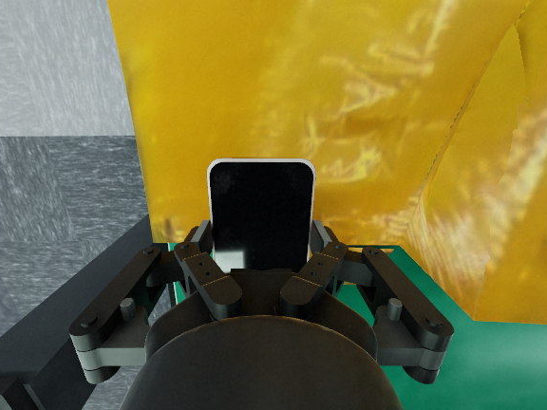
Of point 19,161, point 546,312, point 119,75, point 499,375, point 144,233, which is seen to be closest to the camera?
point 546,312

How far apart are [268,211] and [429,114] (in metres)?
0.200

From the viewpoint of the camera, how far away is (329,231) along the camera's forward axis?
6.58 inches

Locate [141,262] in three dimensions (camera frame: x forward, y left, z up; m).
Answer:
(0.115, 0.070, -0.030)

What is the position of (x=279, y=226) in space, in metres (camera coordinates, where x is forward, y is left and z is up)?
(0.169, -0.003, -0.015)

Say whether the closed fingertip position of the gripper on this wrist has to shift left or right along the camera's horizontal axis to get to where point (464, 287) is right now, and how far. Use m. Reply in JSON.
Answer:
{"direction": "right", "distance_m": 0.171}

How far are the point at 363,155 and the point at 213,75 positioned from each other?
0.169 m

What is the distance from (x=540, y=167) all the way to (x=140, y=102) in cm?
34.8

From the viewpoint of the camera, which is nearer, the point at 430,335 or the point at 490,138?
the point at 430,335

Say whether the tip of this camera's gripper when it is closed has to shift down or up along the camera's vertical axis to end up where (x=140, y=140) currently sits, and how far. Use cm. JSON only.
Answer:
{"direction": "up", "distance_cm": 8.5}

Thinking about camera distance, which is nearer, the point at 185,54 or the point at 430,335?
the point at 430,335

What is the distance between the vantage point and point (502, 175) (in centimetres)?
19.9

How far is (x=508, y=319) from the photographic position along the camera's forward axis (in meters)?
0.196

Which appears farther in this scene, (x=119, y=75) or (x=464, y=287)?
(x=119, y=75)

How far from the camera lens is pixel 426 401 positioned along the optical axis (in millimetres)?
415

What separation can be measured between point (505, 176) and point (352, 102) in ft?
0.454

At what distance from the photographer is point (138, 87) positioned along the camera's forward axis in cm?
21.1

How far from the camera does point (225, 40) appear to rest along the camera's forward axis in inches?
7.92

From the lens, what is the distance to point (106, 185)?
99.5 centimetres

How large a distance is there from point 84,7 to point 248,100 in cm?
104.1

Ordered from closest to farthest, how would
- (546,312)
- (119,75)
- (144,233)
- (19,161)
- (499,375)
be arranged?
(546,312)
(499,375)
(144,233)
(119,75)
(19,161)

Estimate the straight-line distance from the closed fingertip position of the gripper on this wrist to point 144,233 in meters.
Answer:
0.744

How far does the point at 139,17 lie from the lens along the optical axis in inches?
7.54

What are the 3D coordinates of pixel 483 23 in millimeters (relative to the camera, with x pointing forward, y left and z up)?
(215, -183, 161)

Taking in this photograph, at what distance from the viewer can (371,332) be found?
84 millimetres

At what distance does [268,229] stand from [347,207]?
5.17 inches

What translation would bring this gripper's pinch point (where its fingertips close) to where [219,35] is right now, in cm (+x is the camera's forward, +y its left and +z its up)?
(1.8, 3.8, 16.9)
